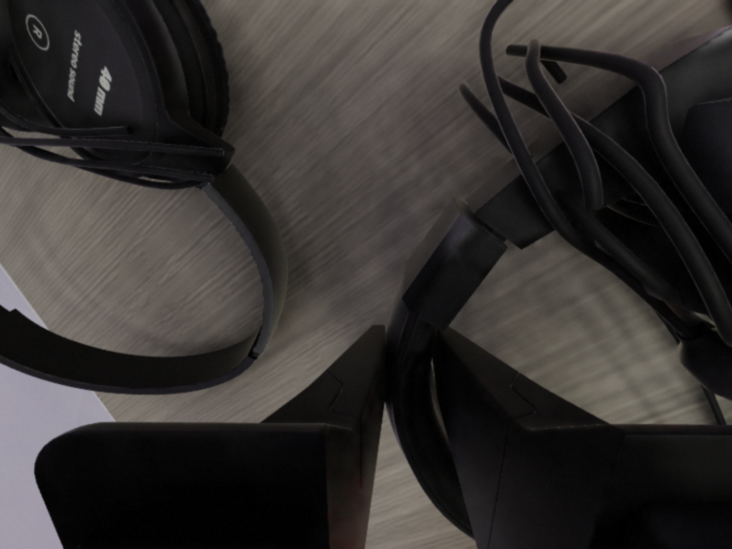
[INFO] point 117,131 camera range (centimetres): 11.9
[INFO] point 10,38 camera depth (centimetres): 12.5
[INFO] depth at point 681,377 (centimetres): 12.9
[INFO] camera depth of point 214,286 (centimetres): 19.1
[INFO] measured distance point 117,131 to point 460,118 (centimetres): 11.4
